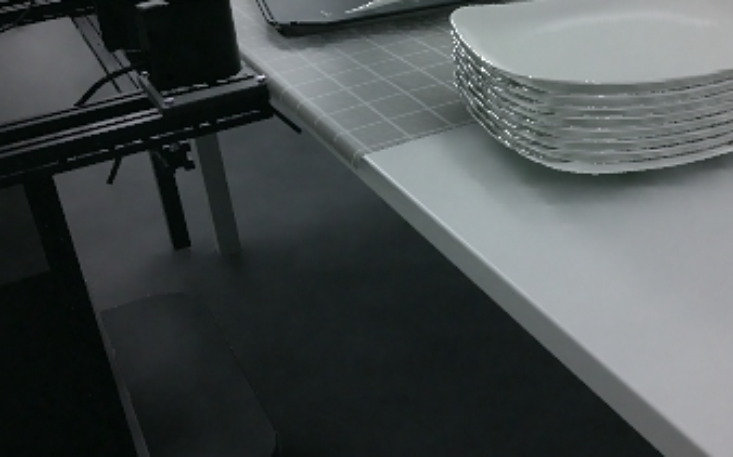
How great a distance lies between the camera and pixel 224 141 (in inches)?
111.27

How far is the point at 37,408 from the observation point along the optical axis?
1.186 metres

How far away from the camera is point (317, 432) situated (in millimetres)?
1627

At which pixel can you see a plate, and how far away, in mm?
[658, 120], 624 mm

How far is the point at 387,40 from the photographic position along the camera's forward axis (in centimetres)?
101.4

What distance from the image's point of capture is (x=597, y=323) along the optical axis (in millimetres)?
518

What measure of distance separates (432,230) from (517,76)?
0.392ft

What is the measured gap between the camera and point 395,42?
39.50 inches

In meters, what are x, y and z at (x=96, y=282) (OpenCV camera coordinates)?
(-0.602, 0.120, 2.180)

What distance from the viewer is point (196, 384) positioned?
1.461m

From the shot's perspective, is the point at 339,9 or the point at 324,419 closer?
the point at 339,9

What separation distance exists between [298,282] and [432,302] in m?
0.312

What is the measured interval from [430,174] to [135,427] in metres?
0.753

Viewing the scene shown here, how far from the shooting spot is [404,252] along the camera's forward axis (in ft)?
6.957

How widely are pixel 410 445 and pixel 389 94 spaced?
33.32 inches

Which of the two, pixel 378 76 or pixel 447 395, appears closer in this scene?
pixel 378 76

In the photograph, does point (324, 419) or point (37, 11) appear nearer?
point (37, 11)

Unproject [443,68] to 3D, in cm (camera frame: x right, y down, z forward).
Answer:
(7.4, -15.4, 91.3)
